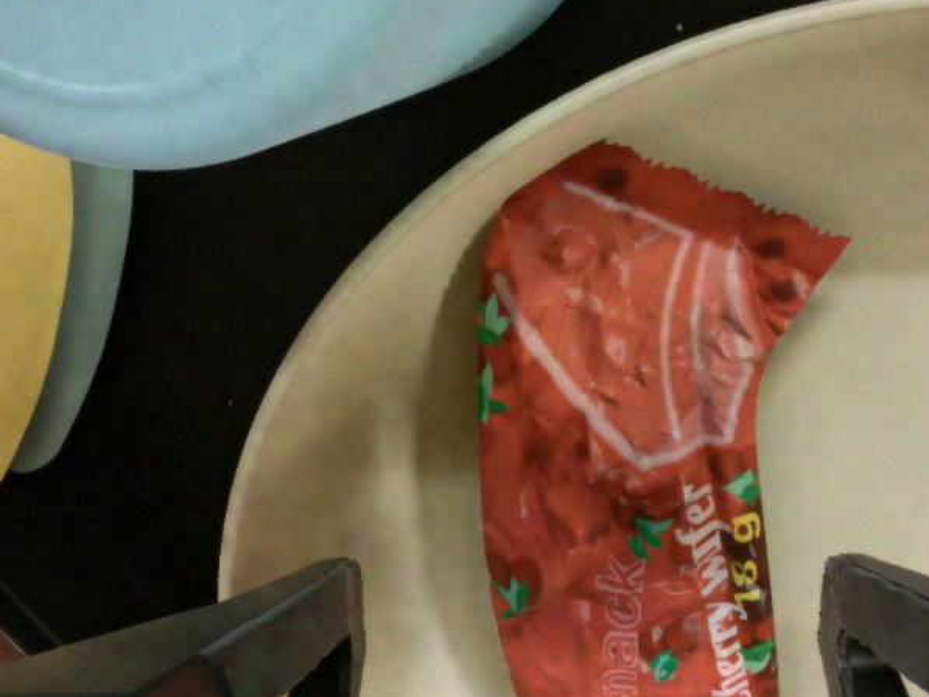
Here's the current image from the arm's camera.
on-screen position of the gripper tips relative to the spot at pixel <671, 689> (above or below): above
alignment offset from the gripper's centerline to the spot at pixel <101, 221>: 8.0 centimeters left; 4.3 centimeters up
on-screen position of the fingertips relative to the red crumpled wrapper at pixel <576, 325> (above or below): below
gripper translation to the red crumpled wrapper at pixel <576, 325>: 0.2 centimeters left; 3.3 centimeters up; 2.1 centimeters forward
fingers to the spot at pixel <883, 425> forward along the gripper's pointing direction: 3.8 centimeters
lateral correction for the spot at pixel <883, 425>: right
